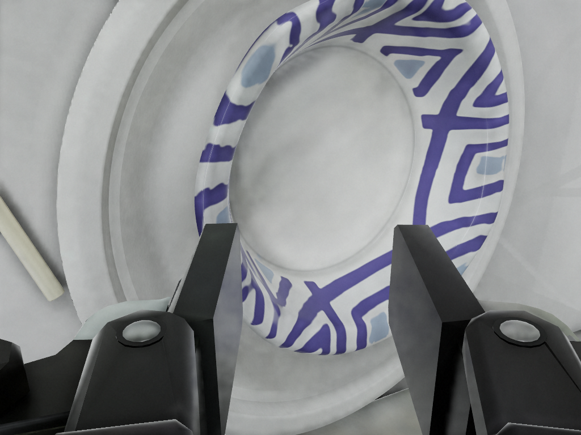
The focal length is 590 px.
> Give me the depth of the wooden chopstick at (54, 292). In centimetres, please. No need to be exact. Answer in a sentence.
The range from the camera to the wooden chopstick at (54, 292) is 20 cm.
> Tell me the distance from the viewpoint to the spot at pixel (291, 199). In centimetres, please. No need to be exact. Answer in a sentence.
The camera is separated from the spot at pixel (291, 199) by 24 cm.
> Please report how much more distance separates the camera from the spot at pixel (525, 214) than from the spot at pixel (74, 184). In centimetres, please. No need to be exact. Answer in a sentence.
The distance from the camera to the spot at pixel (525, 214) minus the distance to the spot at pixel (74, 184) comes out to 18 cm.
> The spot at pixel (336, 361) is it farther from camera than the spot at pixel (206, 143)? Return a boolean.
true
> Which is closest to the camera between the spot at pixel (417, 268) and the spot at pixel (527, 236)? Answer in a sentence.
Of the spot at pixel (417, 268) and the spot at pixel (527, 236), nearest the camera position is the spot at pixel (417, 268).
